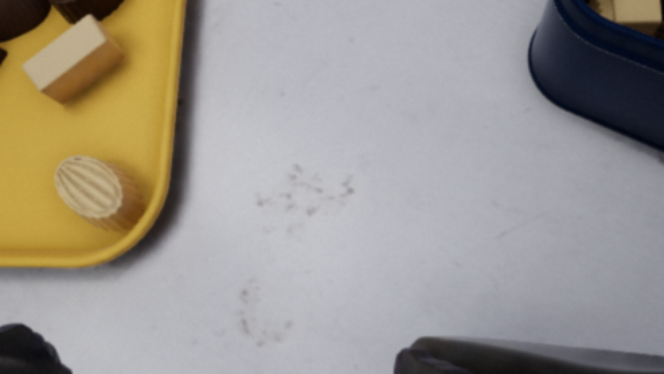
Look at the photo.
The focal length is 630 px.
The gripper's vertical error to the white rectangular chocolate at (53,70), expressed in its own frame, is 2 cm down.
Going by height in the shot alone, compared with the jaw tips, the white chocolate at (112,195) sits higher.
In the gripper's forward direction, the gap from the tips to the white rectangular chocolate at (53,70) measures 17 cm.
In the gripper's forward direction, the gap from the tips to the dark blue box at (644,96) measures 11 cm.
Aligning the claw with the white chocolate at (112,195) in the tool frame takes 6 cm left and 6 cm down.
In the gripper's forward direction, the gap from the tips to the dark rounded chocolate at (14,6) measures 21 cm.
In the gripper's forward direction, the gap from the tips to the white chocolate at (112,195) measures 13 cm.
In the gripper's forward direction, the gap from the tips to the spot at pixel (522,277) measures 10 cm.
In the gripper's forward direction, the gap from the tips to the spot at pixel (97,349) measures 11 cm.
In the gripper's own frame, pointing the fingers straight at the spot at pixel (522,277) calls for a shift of 9 cm right and 7 cm down.
